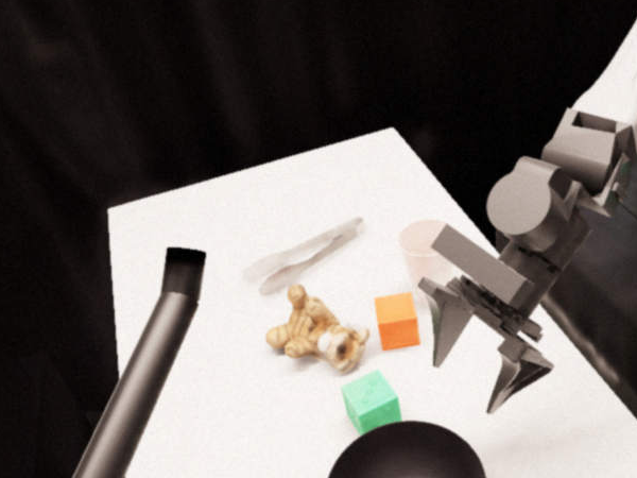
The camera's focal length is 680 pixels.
further back: the brown striped plush toy at column 316, row 326 or the spot at column 443, row 78: the spot at column 443, row 78
proximity winner the spot at column 454, row 177 vs the spot at column 584, row 396: the spot at column 584, row 396
measured depth of the spot at column 316, row 253: 1.12m
